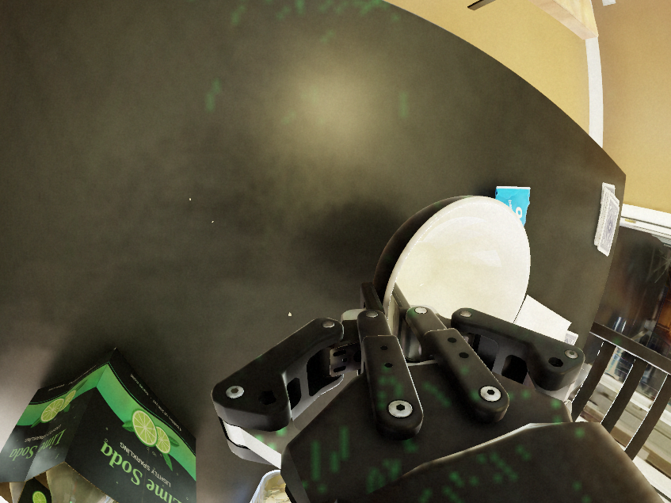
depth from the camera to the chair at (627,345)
roughly 23.0in
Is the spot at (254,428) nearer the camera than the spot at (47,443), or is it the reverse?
the spot at (254,428)
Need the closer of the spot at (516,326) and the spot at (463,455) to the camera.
the spot at (463,455)
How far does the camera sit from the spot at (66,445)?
roughly 3.5in
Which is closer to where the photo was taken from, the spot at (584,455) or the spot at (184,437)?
the spot at (584,455)
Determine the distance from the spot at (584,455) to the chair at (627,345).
roughly 40.7in
